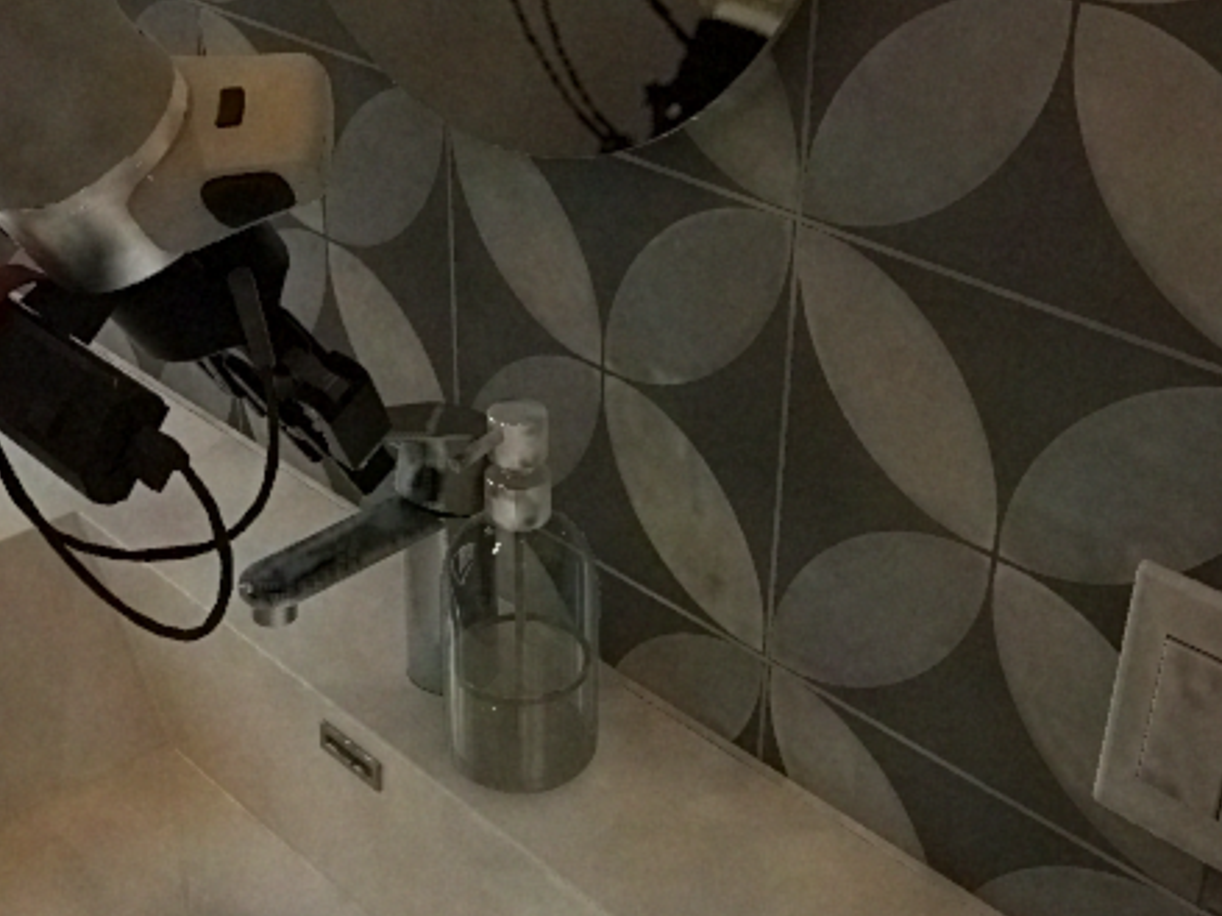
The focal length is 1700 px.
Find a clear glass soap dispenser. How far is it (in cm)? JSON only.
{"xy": [533, 613], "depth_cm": 76.4}
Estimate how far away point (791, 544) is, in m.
0.77
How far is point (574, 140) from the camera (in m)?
0.76
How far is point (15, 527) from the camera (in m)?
1.02
